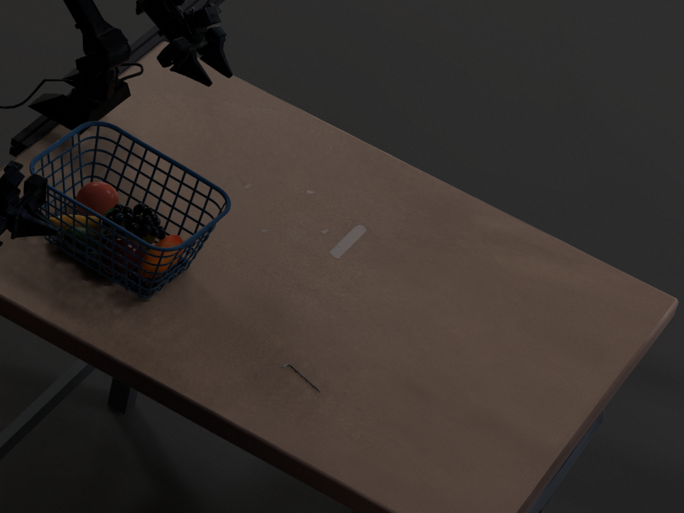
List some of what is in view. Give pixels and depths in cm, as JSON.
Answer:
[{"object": "tape strip", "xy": [343, 245], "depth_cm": 466.3}, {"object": "blue plastic basket", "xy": [184, 244], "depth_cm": 428.8}, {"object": "black grapes", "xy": [155, 230], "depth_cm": 443.1}]

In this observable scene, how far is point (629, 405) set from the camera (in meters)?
5.94

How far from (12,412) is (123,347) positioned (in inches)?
48.54

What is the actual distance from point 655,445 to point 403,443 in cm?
172.0

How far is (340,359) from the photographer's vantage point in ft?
14.46

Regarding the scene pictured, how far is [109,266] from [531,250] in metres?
0.89

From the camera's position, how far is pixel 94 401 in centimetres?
555.2

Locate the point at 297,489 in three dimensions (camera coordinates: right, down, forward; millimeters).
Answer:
(-103, 540, 5472)

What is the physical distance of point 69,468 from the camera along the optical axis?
17.621 feet

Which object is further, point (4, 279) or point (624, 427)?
point (624, 427)

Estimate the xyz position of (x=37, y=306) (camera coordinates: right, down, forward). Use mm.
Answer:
(-558, 93, 4341)

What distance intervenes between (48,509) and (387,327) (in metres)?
1.14

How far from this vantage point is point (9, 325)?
18.667 ft

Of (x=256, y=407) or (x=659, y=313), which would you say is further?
(x=659, y=313)

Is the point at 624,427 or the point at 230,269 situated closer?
the point at 230,269

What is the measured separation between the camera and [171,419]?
5562mm

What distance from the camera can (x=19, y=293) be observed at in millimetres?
4358

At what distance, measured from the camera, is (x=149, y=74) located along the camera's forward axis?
4961mm
